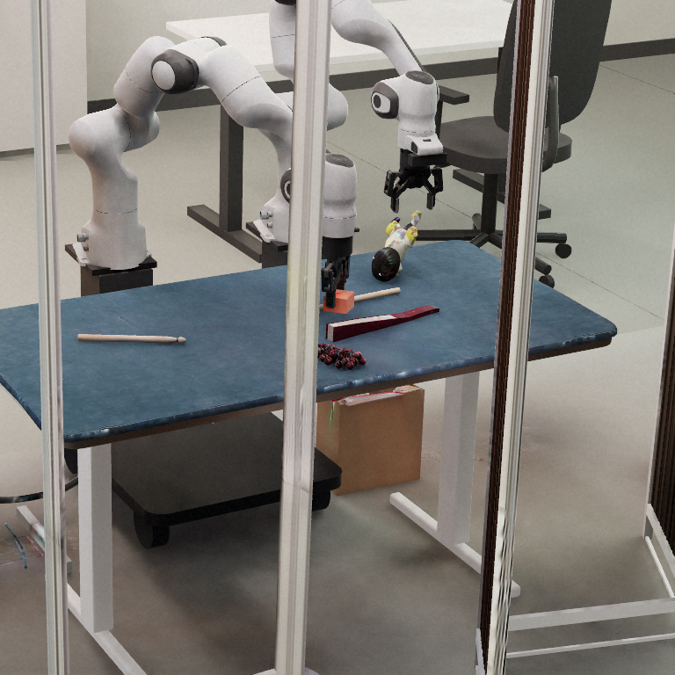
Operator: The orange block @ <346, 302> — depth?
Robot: Approximately 4.46 metres
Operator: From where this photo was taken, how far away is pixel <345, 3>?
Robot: Approximately 4.72 metres
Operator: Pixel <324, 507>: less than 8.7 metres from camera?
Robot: Yes
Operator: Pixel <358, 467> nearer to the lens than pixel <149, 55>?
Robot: No
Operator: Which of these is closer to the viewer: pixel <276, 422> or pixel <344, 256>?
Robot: Pixel <344, 256>
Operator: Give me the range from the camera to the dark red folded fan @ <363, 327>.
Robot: Approximately 4.48 metres
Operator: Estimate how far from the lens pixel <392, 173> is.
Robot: Approximately 4.68 metres
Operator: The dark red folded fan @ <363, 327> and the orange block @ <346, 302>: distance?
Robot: Approximately 0.07 metres
